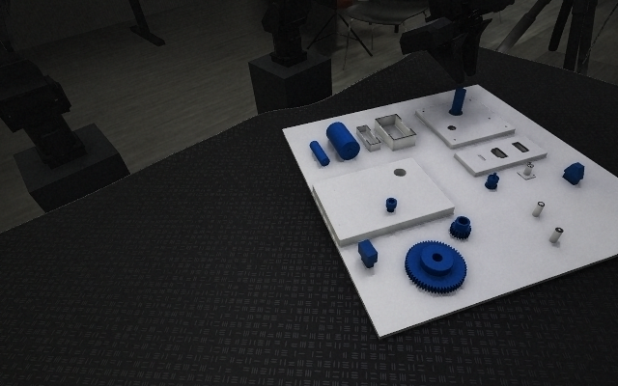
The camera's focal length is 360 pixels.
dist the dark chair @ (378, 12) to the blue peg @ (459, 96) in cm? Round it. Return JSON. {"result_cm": 194}
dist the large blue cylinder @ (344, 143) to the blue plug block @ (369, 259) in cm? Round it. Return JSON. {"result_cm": 20}
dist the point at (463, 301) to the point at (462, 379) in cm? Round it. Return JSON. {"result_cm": 7}
